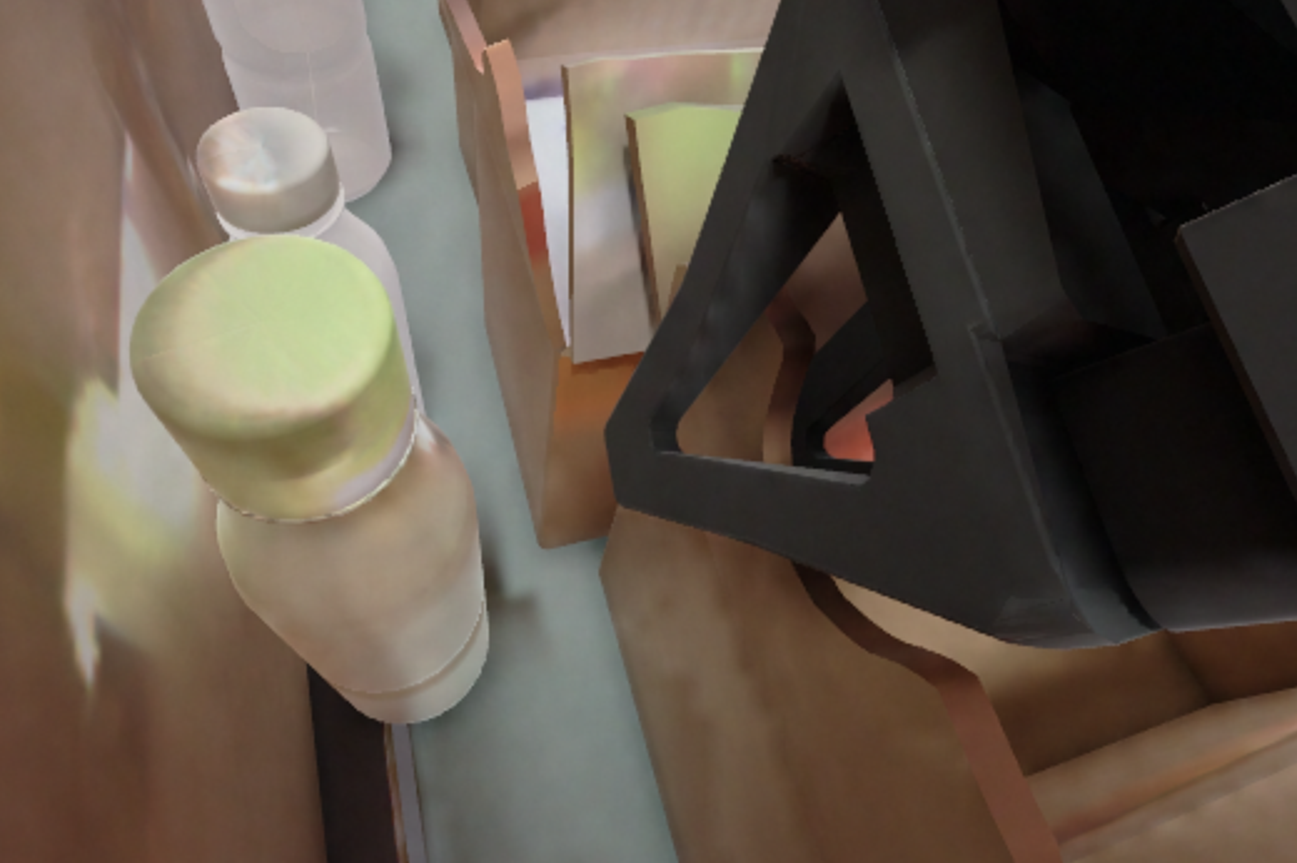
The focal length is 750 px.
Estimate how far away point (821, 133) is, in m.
0.07
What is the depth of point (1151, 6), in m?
0.07
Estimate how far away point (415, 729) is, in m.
0.25
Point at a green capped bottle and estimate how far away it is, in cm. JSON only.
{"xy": [355, 574], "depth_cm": 13.7}
